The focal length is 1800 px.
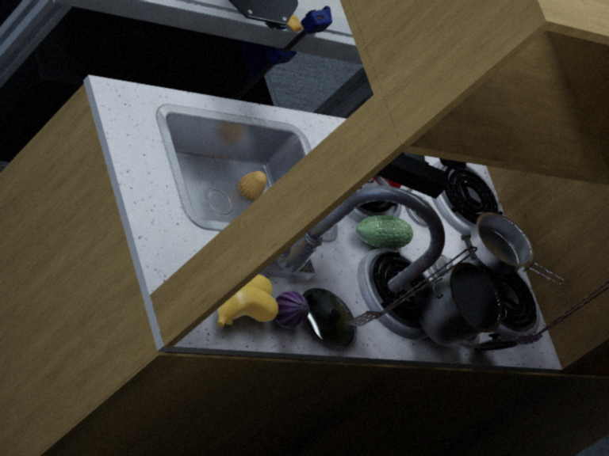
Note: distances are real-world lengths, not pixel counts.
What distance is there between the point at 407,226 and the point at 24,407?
1.780 ft

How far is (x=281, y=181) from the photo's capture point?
188.8 centimetres

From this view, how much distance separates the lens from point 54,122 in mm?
2226

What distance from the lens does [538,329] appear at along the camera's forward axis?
2472 mm

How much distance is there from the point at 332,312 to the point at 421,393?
24.2 cm

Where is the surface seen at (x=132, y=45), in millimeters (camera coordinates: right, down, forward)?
(-245, -260, 2563)

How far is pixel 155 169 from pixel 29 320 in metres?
0.254

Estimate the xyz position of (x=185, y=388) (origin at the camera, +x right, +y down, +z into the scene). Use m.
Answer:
(-0.141, 0.189, 2.128)

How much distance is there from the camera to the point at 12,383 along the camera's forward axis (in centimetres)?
224.5

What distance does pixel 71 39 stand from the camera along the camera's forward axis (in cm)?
249.0

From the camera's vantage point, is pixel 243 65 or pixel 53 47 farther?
pixel 243 65

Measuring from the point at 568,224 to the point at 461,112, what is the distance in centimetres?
66.7

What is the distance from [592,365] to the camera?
278.9 cm

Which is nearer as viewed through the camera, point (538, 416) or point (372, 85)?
point (372, 85)

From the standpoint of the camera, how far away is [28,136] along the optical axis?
2526mm

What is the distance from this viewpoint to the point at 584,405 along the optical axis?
261.0 centimetres
